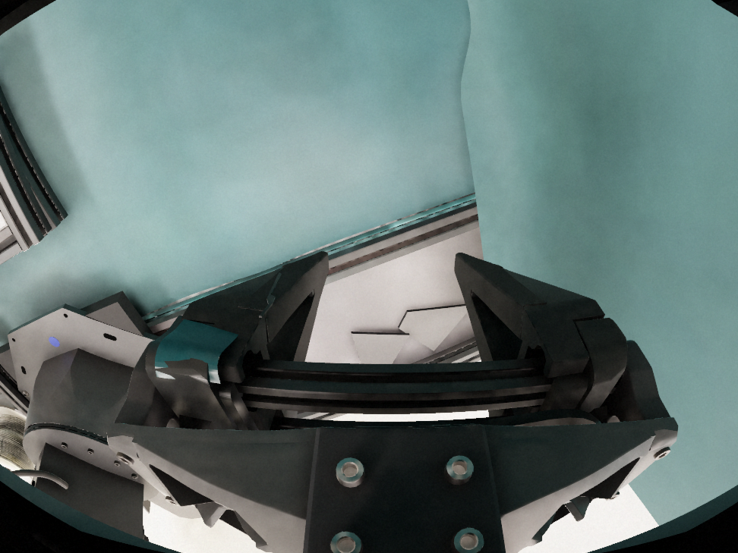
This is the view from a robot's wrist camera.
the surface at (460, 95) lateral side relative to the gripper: Right
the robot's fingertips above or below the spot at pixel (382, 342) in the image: Above
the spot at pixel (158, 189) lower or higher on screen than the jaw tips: Higher
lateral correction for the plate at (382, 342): 0.3 inches left
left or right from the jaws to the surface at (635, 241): Right
